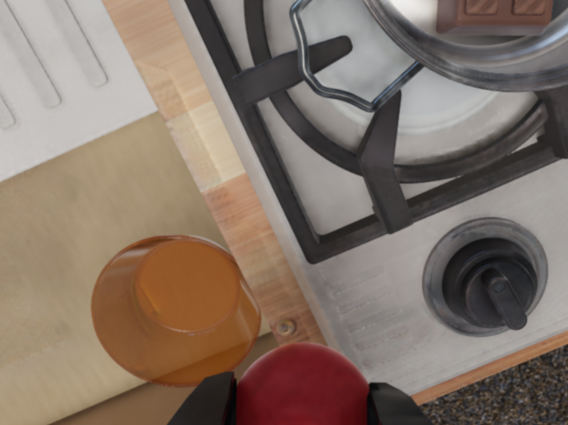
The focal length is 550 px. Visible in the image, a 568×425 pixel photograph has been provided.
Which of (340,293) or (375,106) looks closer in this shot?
(375,106)

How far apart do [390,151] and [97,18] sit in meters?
0.111

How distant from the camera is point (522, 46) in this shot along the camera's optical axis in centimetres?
16.5

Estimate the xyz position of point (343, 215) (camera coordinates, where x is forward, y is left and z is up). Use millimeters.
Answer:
(201, -22, -1)

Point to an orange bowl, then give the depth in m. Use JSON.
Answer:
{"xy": [208, 325], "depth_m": 0.324}

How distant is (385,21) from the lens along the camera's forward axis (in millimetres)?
139

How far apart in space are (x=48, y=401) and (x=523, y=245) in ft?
0.948

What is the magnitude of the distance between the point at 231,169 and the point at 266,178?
0.058ft

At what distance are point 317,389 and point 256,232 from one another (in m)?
0.075

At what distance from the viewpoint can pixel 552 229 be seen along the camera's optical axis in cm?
20.5

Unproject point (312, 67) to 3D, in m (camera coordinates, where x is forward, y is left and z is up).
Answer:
(0.167, -0.009, 0.045)

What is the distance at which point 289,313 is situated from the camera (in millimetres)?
225

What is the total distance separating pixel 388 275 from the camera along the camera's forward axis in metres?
0.209

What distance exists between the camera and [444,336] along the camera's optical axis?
217 mm

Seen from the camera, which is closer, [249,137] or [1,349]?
[249,137]

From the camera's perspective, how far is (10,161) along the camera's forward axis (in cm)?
20.4

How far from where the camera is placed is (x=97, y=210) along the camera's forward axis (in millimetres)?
308

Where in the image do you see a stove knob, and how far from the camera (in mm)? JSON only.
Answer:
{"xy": [488, 286], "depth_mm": 187}

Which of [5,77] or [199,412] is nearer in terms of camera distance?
[199,412]
